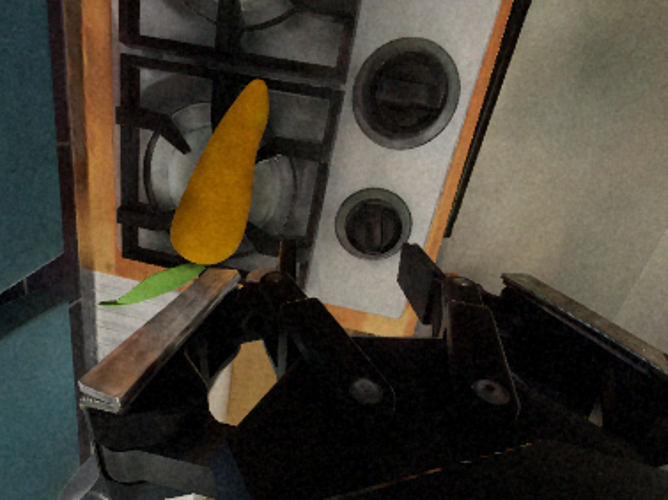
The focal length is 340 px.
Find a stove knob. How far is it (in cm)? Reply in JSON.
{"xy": [362, 220], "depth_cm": 21.4}
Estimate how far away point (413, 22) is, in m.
0.188
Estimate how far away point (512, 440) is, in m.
0.066
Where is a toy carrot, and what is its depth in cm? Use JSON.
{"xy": [209, 203], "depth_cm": 18.3}
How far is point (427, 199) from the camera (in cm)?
21.6
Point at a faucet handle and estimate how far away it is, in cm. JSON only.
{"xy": [89, 468], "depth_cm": 24.2}
